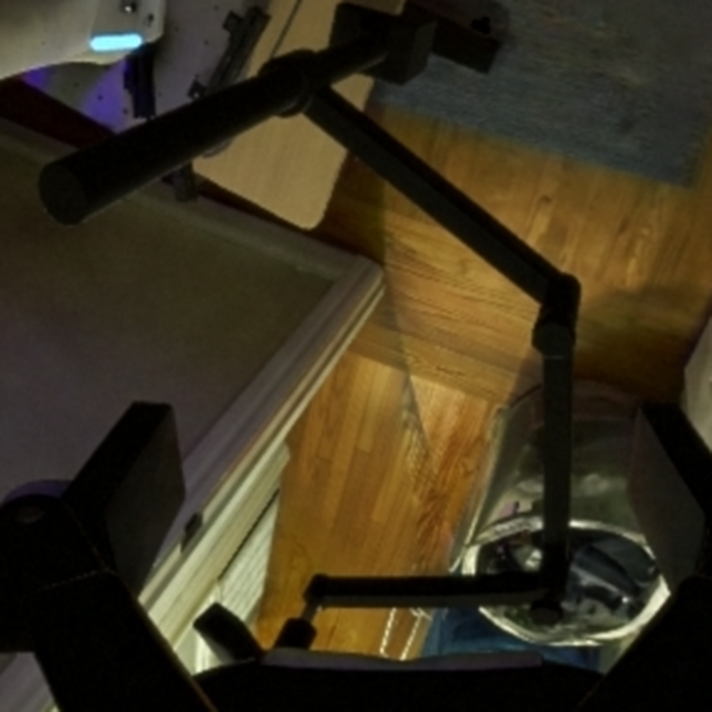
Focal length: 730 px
How far off is point [18, 550] from whoever took this picture? (in inches) No need to be exact. Answer: 3
Estimate the distance that separates point [43, 485] and point [461, 693]. (in inches) No need to be exact. Answer: 3
What depth would a depth sensor at the camera report for point [423, 589]? (in inches) No need to be exact. Answer: 24
In this picture, how far from the camera is point [461, 693]? (in inches) No need to be exact. Answer: 3
Find the distance between point [18, 550] and point [423, 589]. (in inches) No need to be exact. Answer: 22
